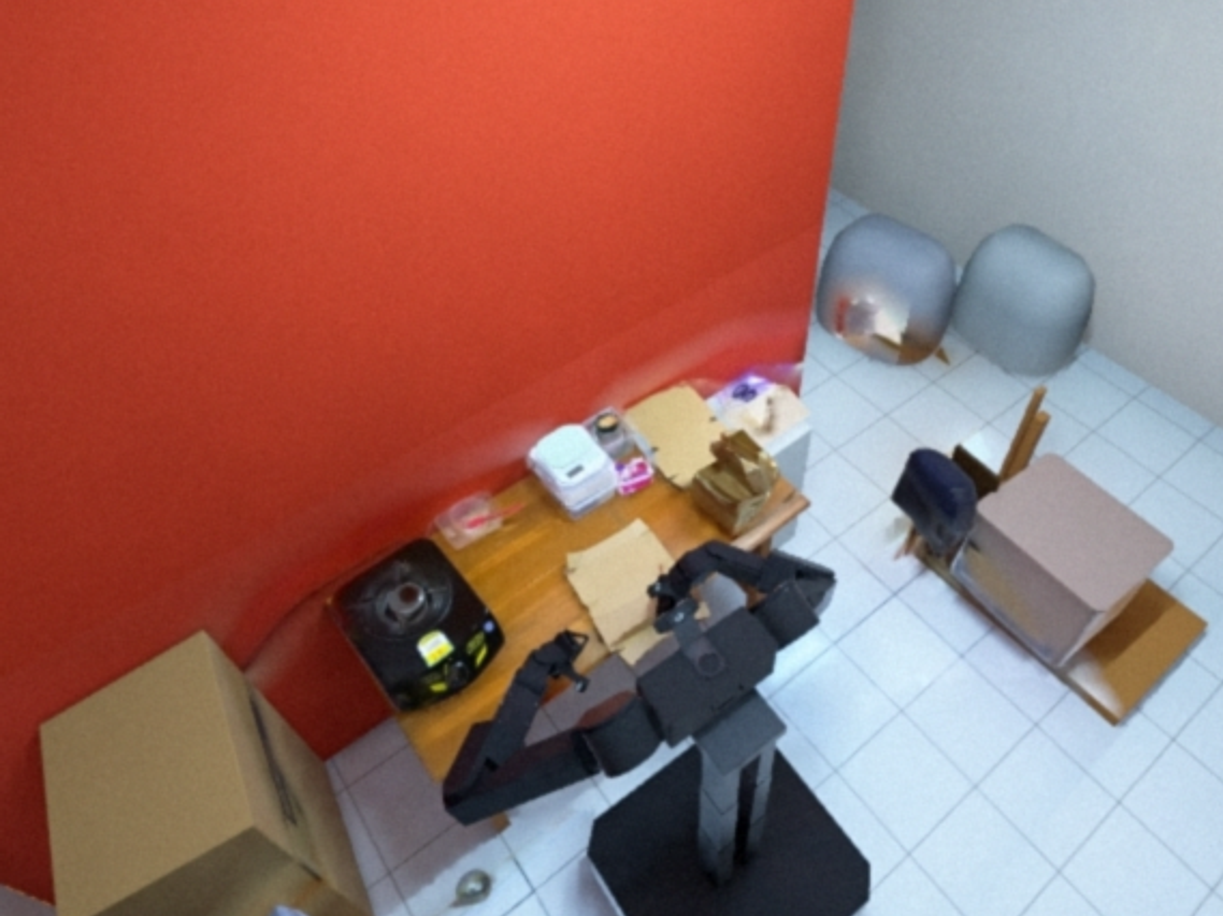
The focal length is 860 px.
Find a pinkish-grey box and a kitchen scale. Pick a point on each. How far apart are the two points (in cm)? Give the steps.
Pinkish-grey box: pixel (1062, 579), depth ≈ 264.5 cm
Kitchen scale: pixel (566, 450), depth ≈ 242.4 cm
Difference across the image ≈ 155.2 cm
Depth difference = 264.5 - 242.4 = 22.1 cm
Distance = √(difference across the image² + depth difference²) = √(155.2² + 22.1²) = 156.8 cm
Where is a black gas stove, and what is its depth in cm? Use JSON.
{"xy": [443, 669], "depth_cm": 207.0}
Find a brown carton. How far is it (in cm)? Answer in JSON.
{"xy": [179, 783], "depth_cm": 183.1}
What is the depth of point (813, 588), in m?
1.935
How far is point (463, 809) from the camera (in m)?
1.674
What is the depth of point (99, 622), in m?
1.873
